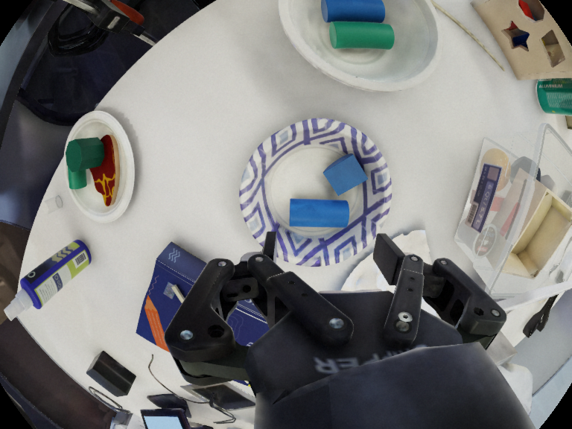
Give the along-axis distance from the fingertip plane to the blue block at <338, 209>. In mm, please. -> 61 millimeters
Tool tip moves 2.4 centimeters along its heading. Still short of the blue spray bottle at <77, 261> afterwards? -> Yes
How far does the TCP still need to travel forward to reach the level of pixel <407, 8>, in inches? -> 2 inches
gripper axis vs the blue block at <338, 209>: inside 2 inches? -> Yes
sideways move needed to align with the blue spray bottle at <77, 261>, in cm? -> Left by 36 centimeters
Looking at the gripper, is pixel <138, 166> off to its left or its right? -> Left
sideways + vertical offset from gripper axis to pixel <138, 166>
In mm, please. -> Left by 214 millimeters; up by 49 millimeters
